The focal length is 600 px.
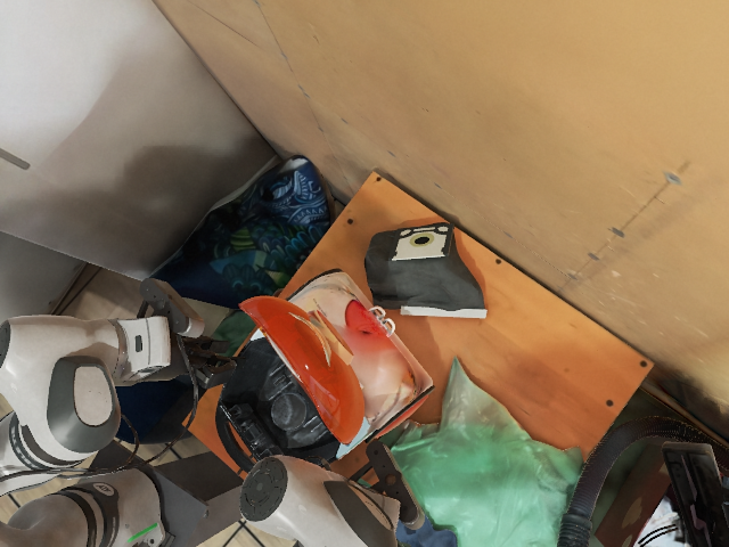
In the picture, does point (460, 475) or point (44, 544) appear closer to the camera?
point (44, 544)

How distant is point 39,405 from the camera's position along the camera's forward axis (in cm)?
65.4

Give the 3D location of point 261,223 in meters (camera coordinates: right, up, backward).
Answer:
(-0.296, 0.142, -1.716)

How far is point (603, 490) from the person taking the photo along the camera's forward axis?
113.3 centimetres

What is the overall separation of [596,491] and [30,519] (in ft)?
2.663

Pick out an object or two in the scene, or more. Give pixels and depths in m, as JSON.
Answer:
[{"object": "vacuum hose", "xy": [587, 495], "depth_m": 0.895}, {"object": "grey filter bag", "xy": [402, 282], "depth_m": 0.982}]

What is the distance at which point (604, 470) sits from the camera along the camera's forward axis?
0.927 meters

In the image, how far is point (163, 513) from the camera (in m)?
1.054

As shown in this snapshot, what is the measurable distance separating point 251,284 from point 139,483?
776 millimetres

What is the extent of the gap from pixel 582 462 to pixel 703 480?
6.99 inches

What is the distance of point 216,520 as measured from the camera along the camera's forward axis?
1347 millimetres

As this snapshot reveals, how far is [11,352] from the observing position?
653 mm

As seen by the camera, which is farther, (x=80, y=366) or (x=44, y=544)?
(x=44, y=544)

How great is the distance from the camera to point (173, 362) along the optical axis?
82.7 centimetres

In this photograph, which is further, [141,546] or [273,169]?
[273,169]

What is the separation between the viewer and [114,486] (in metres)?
0.977

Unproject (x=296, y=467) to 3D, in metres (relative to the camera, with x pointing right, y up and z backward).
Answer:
(-0.074, -0.213, -0.654)

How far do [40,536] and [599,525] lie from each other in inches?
36.73
